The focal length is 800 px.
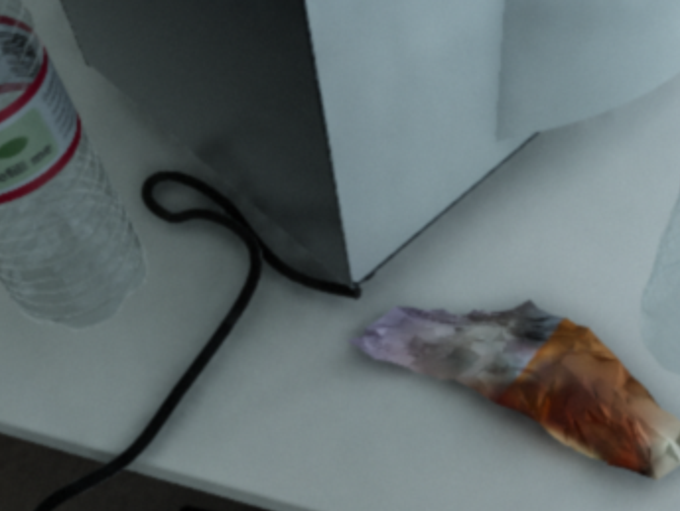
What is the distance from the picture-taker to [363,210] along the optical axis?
322 millimetres

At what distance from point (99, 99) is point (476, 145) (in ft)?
0.794

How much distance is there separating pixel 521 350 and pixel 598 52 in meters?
0.133

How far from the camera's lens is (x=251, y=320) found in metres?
0.381

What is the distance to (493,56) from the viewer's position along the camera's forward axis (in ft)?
1.059

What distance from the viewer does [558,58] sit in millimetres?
334

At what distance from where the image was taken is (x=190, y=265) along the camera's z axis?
40.3 centimetres

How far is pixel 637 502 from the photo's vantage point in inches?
12.30

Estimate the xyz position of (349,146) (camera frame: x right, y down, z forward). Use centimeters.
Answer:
(0.4, -4.0, 29.0)

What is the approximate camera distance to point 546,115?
0.361 metres

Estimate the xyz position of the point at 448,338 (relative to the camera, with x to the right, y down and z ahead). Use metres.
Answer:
(0.048, 0.036, 0.350)

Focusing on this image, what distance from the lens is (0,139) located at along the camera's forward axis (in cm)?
28.6
